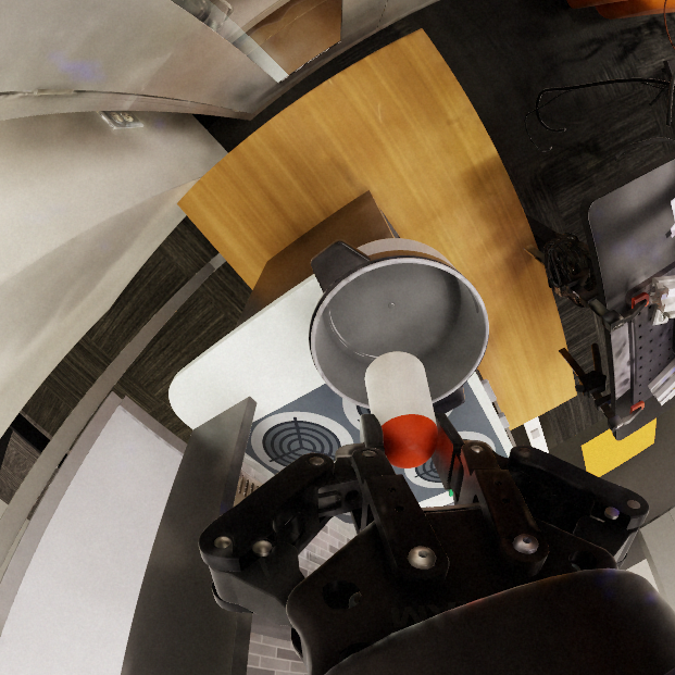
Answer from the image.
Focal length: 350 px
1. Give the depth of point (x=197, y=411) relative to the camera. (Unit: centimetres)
36.0 cm or so.
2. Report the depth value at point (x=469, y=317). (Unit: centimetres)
I'd estimate 26.0 cm.
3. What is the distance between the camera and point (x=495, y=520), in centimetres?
The camera is 7.5 cm from point (x=495, y=520).
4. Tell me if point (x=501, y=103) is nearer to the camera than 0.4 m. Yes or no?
No.
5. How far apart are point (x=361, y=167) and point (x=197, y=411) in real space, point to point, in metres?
Estimated: 0.595 m.
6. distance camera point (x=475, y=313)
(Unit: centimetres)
I'd say 24.3 cm.
